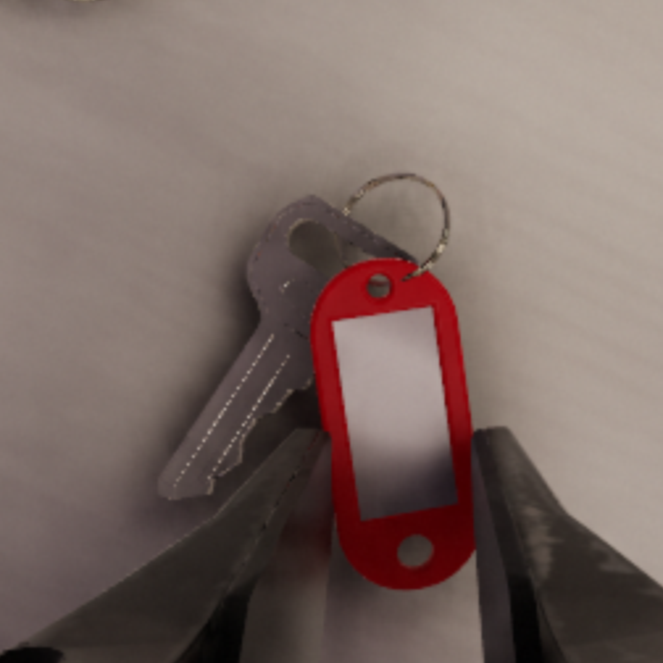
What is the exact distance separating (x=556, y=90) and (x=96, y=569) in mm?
106

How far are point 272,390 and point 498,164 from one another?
0.051 metres

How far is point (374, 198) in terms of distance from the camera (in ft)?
0.523

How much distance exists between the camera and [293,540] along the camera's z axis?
0.370 ft

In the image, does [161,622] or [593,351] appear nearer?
[161,622]

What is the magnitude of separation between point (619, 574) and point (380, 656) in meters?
0.084

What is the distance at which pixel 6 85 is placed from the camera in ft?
0.518

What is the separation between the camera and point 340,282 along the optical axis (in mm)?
143

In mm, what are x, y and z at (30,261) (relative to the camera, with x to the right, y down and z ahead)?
(-46, -11, 160)

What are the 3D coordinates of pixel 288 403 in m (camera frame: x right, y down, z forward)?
(-0.007, 0.011, 0.162)

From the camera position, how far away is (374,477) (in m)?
0.148

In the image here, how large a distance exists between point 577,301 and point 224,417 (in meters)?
0.059

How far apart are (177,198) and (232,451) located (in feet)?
0.133

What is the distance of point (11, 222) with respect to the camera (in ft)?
0.524

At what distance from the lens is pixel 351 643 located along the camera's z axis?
0.165 meters

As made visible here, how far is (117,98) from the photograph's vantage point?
0.519 ft

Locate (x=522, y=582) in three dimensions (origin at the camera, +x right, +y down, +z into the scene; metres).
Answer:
(0.017, 0.022, 0.089)

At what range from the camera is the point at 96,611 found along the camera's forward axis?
0.088 m

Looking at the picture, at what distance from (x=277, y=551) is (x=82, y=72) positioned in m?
0.089
